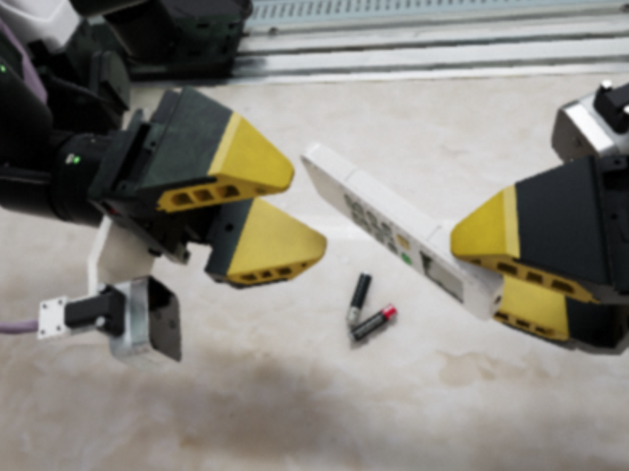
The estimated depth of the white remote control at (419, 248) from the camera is 0.28 meters.
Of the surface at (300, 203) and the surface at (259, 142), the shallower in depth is the surface at (259, 142).
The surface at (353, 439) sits 0.42 meters from the camera.
